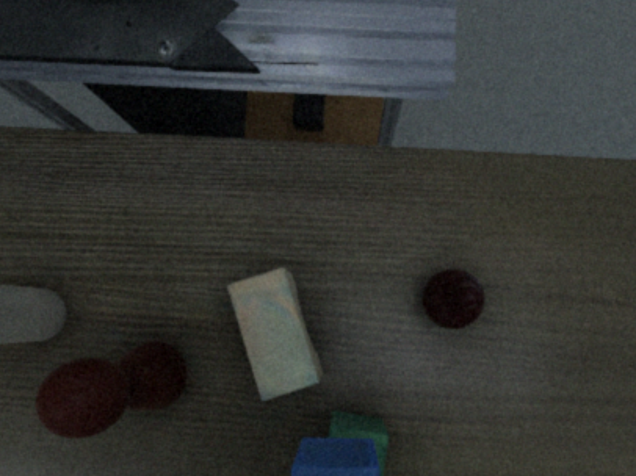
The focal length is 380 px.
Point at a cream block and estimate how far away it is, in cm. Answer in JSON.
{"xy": [271, 310], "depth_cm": 18.7}
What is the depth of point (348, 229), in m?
0.220
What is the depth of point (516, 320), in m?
0.218
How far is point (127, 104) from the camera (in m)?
0.576
